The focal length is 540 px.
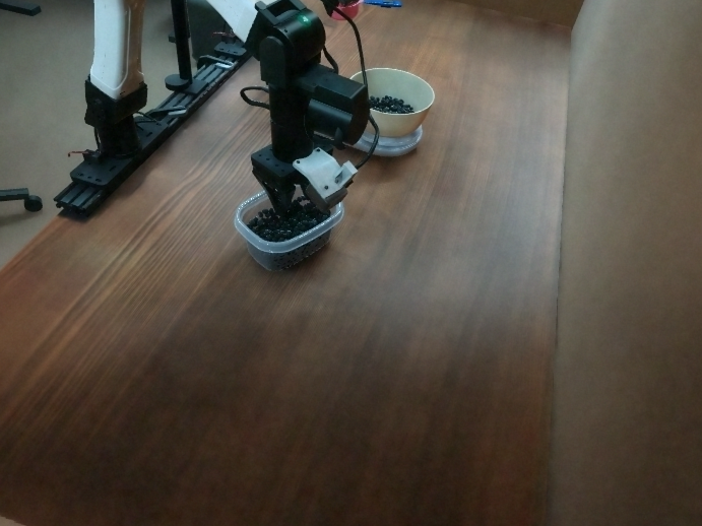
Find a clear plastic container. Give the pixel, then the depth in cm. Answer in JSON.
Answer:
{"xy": [256, 204], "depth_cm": 82.7}

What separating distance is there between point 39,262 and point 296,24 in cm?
51.9

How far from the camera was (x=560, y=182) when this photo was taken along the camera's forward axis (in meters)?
1.047

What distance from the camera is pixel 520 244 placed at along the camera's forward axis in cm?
91.8

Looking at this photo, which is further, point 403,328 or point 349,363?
point 403,328

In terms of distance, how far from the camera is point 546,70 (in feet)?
4.468

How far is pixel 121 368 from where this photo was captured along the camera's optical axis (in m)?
0.692

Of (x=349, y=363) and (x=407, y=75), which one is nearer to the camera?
(x=349, y=363)

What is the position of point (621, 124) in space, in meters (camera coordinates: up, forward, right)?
(0.205, 0.797, 0.399)

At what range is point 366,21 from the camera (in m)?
1.463

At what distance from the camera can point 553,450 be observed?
0.665 meters

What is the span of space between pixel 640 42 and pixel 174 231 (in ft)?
2.571

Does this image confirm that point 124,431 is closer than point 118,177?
Yes

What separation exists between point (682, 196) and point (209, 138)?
0.808 metres

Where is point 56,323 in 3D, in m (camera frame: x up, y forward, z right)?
(-0.082, 0.728, -0.400)

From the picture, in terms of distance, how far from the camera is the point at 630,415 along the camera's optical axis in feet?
1.619

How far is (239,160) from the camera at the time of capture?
3.290 feet

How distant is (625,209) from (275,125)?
451 mm
